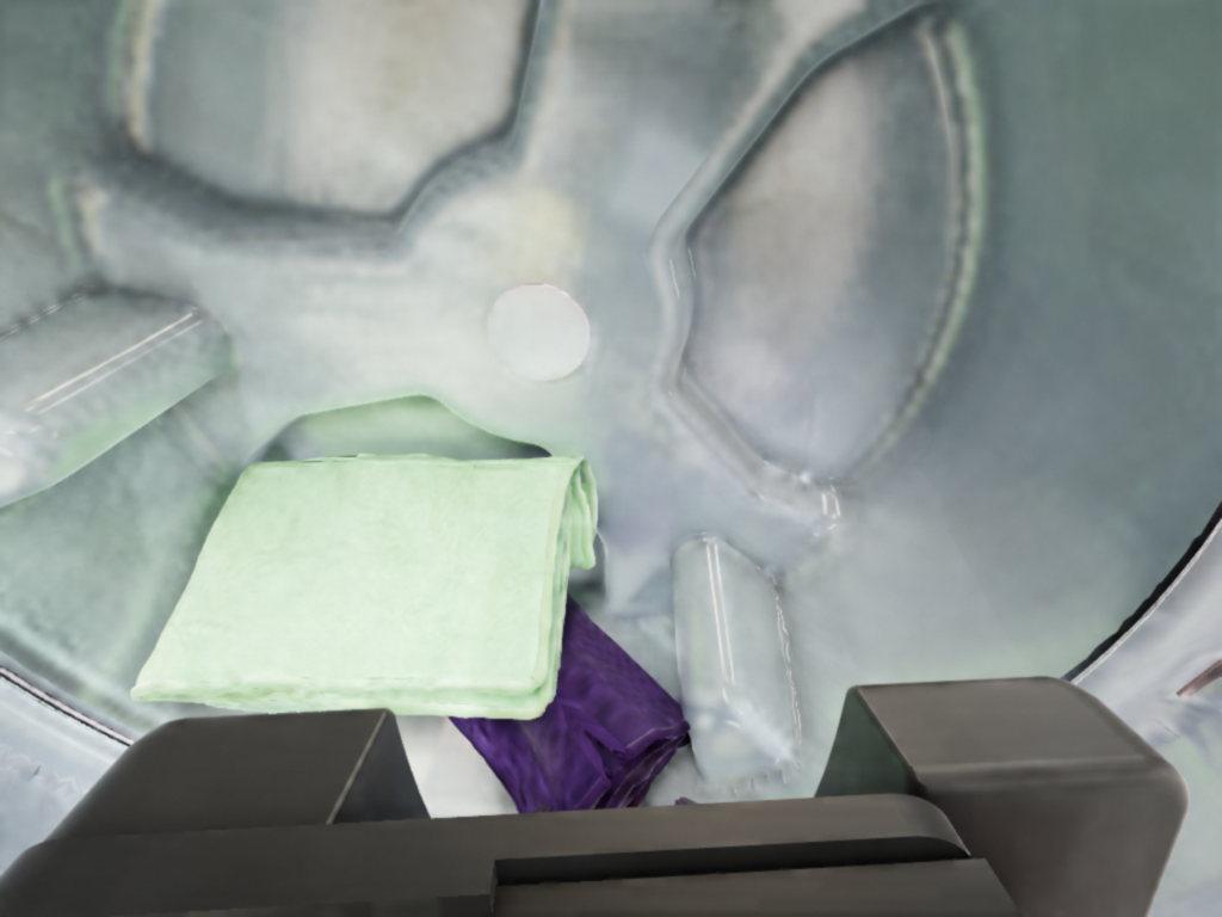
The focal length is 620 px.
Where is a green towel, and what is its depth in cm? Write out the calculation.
Position in the image: (334, 542)
Edges: (191, 577), (566, 587)
Size in pixels = √((566 - 191)² + (587 - 577)²) = 375 px
Real size ≈ 9.6 cm
Distance = focal length · real size / size in pixels = 620 · 9.6 / 375 = 15.9 cm
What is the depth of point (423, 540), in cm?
16.5
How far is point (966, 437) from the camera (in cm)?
15.5
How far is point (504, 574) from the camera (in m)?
0.164
